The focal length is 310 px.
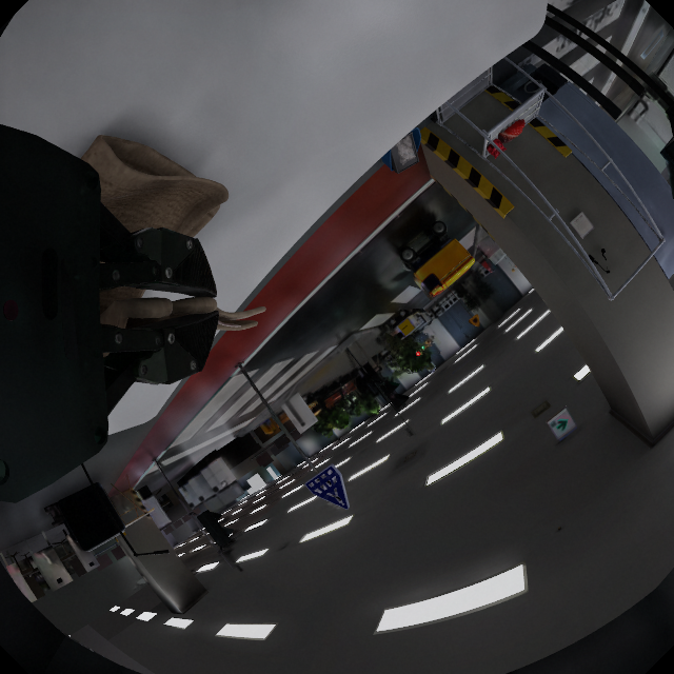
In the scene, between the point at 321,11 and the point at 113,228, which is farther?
the point at 321,11

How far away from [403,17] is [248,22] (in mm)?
169

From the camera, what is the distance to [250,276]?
1.573 feet

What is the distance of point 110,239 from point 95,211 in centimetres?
3.3

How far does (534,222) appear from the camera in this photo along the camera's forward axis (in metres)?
1.545

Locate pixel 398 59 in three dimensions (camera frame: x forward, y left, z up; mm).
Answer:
(250, -69, 310)

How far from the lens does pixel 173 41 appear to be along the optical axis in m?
0.124

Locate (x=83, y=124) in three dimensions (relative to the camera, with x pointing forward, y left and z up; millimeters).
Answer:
(132, 176, 148)

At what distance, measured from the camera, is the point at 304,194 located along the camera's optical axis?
1.278 feet

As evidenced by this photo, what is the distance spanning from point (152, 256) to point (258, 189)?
25.4cm

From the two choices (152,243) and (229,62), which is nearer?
(152,243)

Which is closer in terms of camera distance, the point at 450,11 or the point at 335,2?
the point at 335,2

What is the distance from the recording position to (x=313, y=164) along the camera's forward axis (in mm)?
346

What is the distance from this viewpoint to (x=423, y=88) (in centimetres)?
31.7

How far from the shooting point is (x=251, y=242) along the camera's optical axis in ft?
1.333

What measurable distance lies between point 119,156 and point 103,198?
35 mm

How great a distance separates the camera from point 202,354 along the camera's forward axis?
0.162 meters
